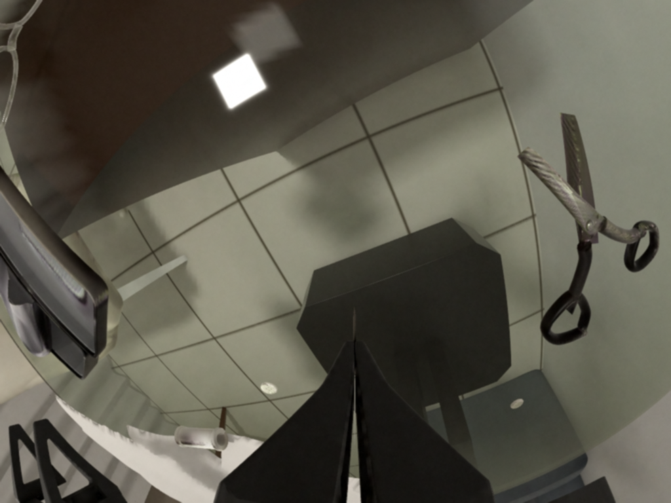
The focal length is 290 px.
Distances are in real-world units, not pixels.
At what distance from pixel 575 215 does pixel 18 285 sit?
1.416ft

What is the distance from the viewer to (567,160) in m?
0.104

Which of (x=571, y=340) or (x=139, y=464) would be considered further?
(x=139, y=464)

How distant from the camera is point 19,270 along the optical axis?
125 millimetres

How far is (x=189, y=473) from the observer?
0.256 metres

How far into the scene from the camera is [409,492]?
0.033m

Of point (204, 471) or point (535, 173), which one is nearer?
point (535, 173)

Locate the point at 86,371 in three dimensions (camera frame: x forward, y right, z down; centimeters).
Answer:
(16.0, -20.3, 9.8)

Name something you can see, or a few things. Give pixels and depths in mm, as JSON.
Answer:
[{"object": "black handled scissors", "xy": [581, 202], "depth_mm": 108}, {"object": "white thread spool", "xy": [206, 435], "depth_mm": 194}]

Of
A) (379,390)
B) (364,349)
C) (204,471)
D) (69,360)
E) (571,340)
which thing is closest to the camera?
(379,390)

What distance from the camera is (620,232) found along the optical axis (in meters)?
0.108

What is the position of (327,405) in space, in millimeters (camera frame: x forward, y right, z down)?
(61, -2, 36)

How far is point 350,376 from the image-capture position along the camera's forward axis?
0.247 ft

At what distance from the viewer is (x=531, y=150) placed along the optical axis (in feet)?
0.343

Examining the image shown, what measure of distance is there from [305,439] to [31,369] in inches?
45.89

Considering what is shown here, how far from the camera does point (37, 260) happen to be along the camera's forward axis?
0.430 feet

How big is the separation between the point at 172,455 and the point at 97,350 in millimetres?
195

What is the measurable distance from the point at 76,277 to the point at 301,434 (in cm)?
15.7
